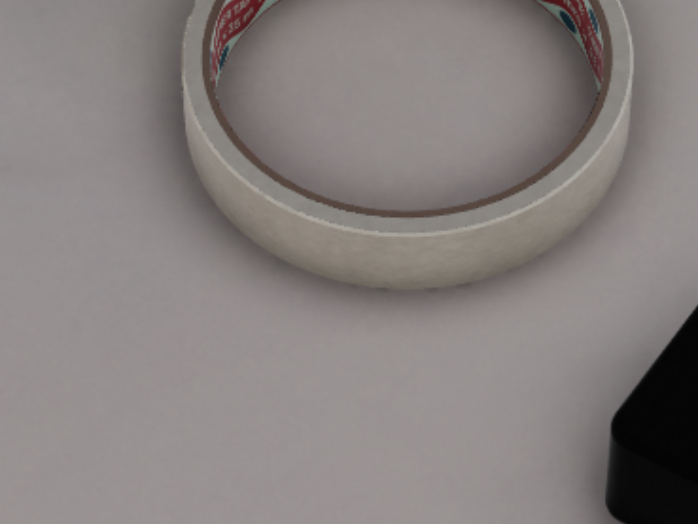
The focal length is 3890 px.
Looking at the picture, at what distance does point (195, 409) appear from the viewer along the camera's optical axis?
2.489 ft

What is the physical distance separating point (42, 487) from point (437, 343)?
0.083m

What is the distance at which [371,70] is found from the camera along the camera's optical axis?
0.808 m

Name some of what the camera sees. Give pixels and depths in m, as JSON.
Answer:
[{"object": "masking tape roll", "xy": [572, 188], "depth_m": 0.769}]

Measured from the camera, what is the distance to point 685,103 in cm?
80.2

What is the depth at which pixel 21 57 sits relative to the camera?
2.661 feet

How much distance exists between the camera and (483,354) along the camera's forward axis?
0.765 metres

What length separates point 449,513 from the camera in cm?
74.4

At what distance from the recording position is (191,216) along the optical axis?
0.786 metres

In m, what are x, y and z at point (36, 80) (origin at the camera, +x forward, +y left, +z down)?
(0.807, 0.065, -0.038)

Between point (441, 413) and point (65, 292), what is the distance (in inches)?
3.16

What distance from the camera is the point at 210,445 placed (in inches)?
29.67

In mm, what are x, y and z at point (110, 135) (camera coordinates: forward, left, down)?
(799, 49, -26)
